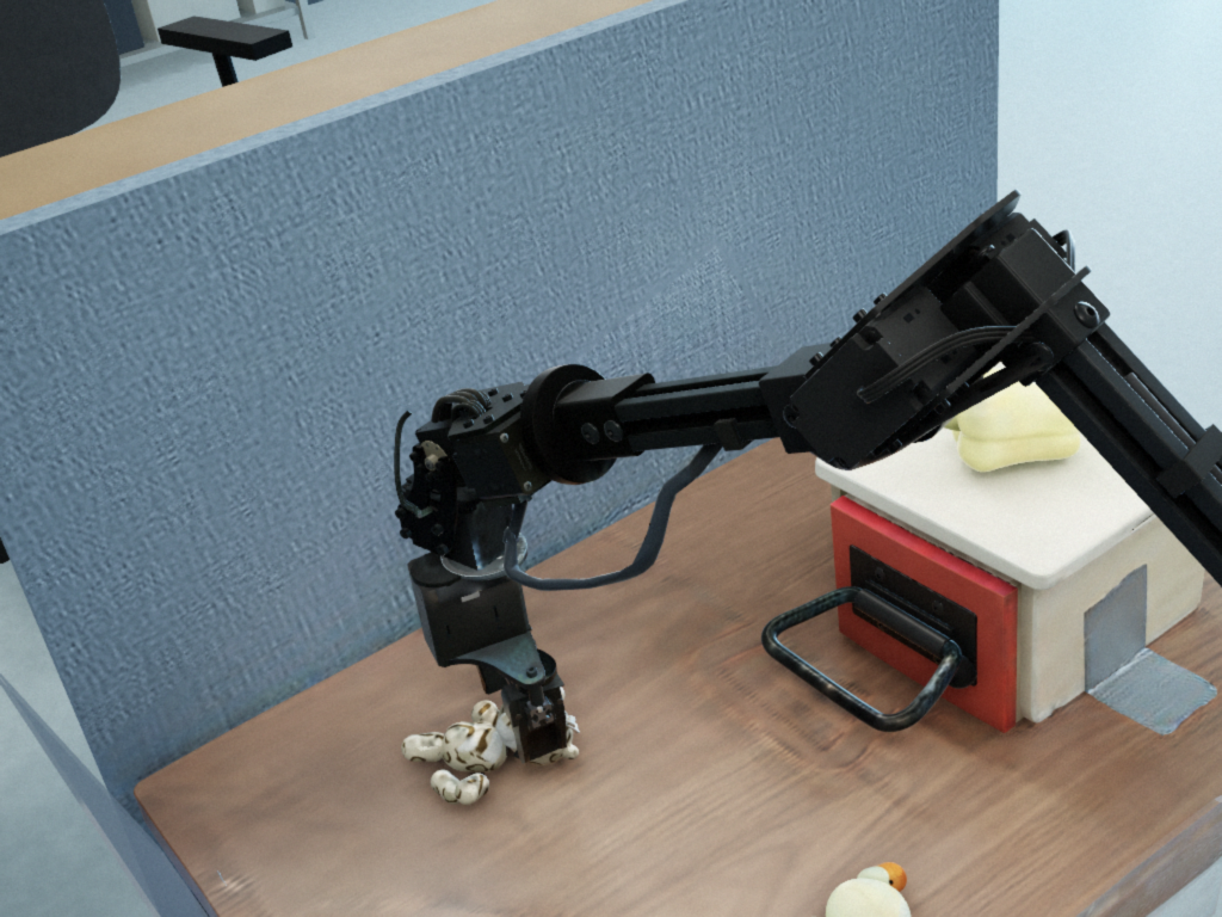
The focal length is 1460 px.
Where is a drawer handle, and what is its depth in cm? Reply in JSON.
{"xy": [964, 632], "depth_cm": 70.7}
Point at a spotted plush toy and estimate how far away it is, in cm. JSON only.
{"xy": [467, 748], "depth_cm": 73.3}
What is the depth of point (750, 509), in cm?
91.6
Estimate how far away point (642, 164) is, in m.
0.840
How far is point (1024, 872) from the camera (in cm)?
64.7
